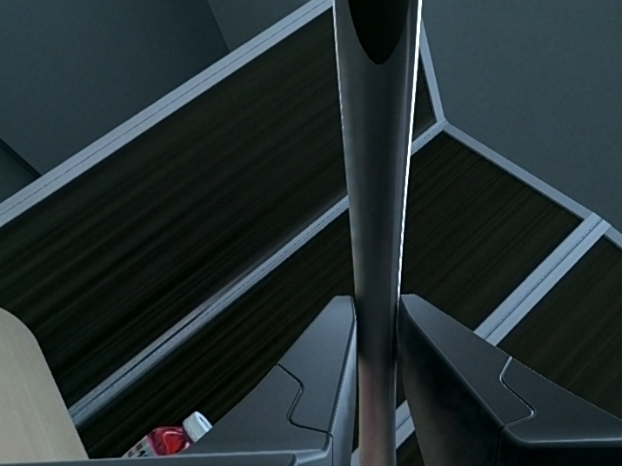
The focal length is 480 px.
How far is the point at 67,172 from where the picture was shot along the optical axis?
88.8 cm

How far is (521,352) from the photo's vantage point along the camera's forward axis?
1013mm

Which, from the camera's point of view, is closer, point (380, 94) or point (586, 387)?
point (380, 94)

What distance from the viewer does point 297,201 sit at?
3.994 feet

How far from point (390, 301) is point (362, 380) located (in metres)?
0.018

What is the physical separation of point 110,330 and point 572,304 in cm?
103.3

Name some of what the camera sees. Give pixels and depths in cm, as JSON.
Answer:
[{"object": "metal ladle", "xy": [377, 185], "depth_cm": 9.6}]

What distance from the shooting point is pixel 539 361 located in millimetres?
1001

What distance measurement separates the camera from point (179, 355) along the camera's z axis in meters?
1.181

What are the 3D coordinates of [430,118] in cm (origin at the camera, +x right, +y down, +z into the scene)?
(34.4, -32.9, 134.6)

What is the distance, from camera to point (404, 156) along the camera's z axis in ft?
0.314

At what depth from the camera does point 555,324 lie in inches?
40.49

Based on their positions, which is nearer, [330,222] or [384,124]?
[384,124]

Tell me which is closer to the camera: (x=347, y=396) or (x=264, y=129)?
(x=347, y=396)

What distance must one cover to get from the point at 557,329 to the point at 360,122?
3.601 ft

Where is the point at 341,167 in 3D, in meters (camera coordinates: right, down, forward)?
(0.082, -0.172, 1.246)

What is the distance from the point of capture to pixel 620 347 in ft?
3.263

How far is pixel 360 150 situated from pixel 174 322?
1164 mm
